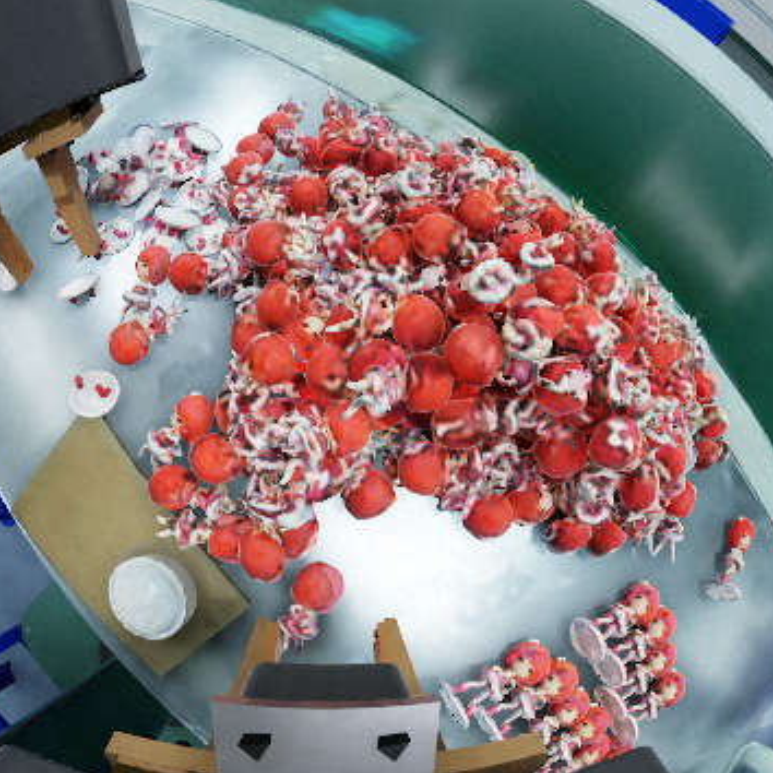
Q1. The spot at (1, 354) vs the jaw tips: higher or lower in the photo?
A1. higher

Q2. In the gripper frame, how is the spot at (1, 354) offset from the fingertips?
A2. left: 186 mm, up: 84 mm and forward: 85 mm

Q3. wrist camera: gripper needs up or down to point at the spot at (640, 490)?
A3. up

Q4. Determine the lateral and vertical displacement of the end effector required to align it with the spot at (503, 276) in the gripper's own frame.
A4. right: 55 mm and up: 113 mm

